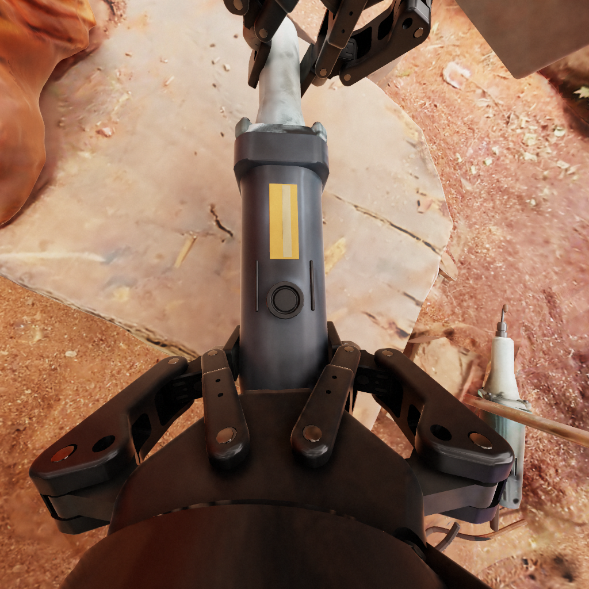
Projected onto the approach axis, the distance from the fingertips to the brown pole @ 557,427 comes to 7.3 cm.
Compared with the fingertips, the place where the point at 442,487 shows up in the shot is lower.
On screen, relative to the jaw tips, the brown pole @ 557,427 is lower.
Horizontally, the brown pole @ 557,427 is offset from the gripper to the right.
